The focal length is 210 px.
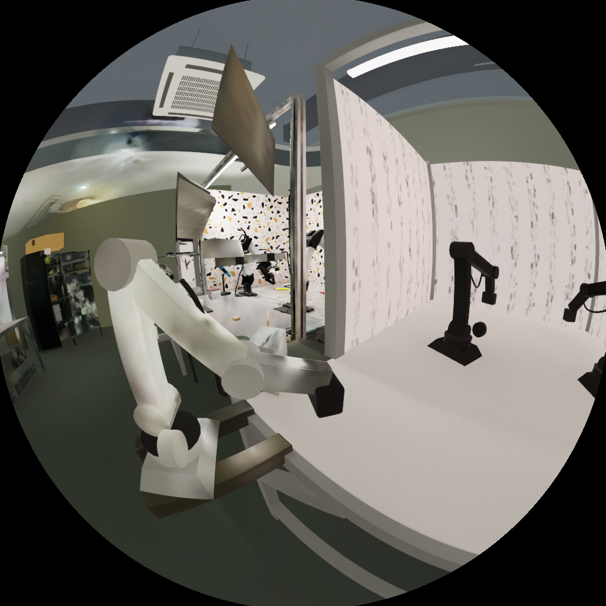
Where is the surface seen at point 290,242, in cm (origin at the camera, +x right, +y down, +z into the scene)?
(-4.2, -20.0, 68.0)

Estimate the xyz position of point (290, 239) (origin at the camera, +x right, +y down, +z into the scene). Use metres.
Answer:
(-0.040, -0.207, 0.676)

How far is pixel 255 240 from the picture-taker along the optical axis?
1.936 meters

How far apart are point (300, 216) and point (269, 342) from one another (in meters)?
0.419

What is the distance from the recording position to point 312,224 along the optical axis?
80.42 inches

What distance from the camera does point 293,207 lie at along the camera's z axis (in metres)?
0.650

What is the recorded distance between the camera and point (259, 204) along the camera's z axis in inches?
74.48

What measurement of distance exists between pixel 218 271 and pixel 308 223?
102.1cm

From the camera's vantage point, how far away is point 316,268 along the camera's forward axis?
6.948ft

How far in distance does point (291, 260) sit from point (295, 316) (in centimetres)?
19.6

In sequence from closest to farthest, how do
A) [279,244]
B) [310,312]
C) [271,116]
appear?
1. [271,116]
2. [310,312]
3. [279,244]

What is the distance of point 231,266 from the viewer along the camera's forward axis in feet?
5.948

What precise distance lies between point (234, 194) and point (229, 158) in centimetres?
71.9

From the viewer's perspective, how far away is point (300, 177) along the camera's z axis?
2.043 feet

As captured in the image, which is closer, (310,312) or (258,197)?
(310,312)

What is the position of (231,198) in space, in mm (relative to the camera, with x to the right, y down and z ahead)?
(-653, -949, 1690)

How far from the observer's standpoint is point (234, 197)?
1707 millimetres

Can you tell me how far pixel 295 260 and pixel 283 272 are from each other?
1.541m

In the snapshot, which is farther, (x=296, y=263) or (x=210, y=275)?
(x=210, y=275)

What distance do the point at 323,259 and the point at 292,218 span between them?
1.398m

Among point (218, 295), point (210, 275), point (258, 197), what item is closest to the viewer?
point (218, 295)

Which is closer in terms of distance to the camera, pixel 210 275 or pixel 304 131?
pixel 304 131

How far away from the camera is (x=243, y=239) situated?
5.036 ft
